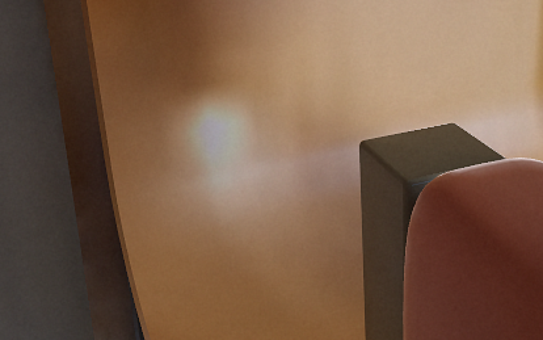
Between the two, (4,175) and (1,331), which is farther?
(1,331)

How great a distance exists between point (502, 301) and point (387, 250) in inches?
3.79

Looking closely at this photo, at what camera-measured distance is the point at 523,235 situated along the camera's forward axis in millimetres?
243

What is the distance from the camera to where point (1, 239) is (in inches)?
19.56

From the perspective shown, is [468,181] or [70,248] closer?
[468,181]

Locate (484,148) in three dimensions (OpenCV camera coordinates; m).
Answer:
(0.074, -0.007, 0.323)

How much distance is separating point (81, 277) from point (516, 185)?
0.31 m

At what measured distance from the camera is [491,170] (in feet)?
0.92

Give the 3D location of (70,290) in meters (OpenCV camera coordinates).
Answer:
(-0.110, 0.066, 0.522)

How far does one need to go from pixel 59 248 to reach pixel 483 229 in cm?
31.0

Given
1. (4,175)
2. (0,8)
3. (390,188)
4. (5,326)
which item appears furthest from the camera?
(5,326)

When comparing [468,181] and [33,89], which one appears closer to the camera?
[468,181]

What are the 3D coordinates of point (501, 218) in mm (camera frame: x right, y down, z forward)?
(62, 13, 252)

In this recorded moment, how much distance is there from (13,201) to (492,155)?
27.1cm

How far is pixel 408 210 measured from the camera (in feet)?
1.01

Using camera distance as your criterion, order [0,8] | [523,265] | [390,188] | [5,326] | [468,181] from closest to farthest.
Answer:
[523,265] → [468,181] → [390,188] → [0,8] → [5,326]

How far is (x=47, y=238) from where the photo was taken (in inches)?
19.90

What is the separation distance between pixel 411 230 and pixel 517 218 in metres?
0.04

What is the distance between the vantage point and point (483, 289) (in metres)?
0.24

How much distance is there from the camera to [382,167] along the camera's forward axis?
1.049ft

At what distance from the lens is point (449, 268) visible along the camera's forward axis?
0.26 meters

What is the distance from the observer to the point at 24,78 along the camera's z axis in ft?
1.54

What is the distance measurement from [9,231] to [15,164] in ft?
0.12
